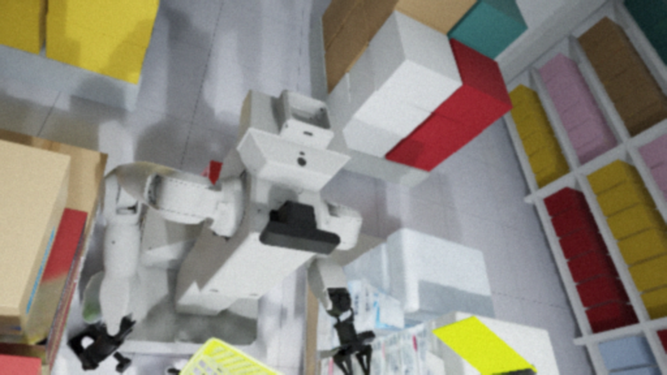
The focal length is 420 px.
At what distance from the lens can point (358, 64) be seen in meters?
2.432

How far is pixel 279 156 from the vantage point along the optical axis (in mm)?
965

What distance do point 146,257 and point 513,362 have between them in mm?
1259

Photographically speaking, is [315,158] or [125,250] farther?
[125,250]

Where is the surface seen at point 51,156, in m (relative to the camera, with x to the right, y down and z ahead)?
(-0.540, -0.059, 0.804)

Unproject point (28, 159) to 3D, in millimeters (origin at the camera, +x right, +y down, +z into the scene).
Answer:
(-568, -52, 780)

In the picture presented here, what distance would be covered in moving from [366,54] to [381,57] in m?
0.199

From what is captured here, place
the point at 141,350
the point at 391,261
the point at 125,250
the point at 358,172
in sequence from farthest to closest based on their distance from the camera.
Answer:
the point at 358,172 → the point at 141,350 → the point at 391,261 → the point at 125,250

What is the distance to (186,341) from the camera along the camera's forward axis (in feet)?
5.027

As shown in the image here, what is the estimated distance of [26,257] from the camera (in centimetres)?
70.5

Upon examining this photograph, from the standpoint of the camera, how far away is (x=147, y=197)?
104.3cm

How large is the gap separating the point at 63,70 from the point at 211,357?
1465mm

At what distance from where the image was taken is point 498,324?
1.250 m

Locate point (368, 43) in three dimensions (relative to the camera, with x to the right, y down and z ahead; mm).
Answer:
(196, -818, 2385)

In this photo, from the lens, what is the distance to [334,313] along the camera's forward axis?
4.222ft

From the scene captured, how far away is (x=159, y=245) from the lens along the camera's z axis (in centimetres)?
151.2

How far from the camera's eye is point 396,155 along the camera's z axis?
2.670m

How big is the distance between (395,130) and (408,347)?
140.4cm

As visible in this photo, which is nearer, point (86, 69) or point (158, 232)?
point (158, 232)

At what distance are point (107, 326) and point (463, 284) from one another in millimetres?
1167

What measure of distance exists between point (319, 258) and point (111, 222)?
2.135 ft

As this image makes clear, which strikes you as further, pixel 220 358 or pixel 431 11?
pixel 431 11

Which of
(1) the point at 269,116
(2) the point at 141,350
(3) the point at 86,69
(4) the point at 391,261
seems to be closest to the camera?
(1) the point at 269,116
